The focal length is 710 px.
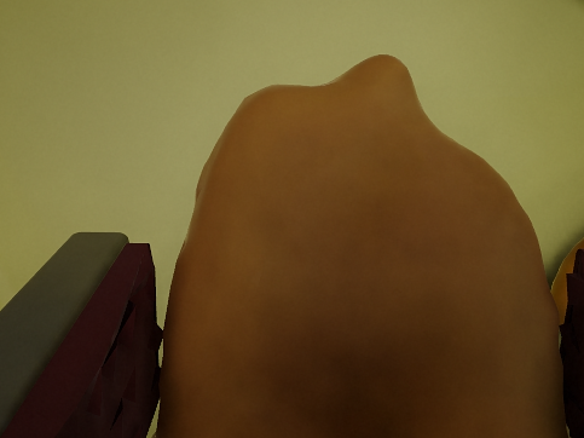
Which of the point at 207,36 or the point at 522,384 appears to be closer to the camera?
the point at 522,384

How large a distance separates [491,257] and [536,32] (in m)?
0.106

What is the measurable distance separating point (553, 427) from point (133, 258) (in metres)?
0.039

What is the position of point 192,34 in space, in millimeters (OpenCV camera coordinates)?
(-21, -40, 153)

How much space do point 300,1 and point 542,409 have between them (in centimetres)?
11.3

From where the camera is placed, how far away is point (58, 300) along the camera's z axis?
0.174 ft

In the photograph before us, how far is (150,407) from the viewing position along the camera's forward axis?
0.066 m

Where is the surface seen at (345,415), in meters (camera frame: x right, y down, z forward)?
(0.004, 0.016, 0.058)

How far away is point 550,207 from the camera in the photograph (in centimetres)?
14.8

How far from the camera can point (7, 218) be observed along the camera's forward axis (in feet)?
0.497

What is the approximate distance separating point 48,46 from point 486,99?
3.71 inches

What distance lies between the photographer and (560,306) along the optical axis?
0.132 metres

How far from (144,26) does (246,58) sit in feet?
0.076

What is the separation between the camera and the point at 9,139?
0.153 metres

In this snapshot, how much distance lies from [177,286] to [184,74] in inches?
3.81

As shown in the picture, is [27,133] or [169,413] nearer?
[169,413]

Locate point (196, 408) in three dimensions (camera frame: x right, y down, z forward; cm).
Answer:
(-0.8, 1.6, 6.1)

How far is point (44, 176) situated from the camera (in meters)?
0.152

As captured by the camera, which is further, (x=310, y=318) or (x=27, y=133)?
(x=27, y=133)

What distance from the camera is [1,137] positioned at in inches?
6.01

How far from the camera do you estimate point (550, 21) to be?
5.94 inches
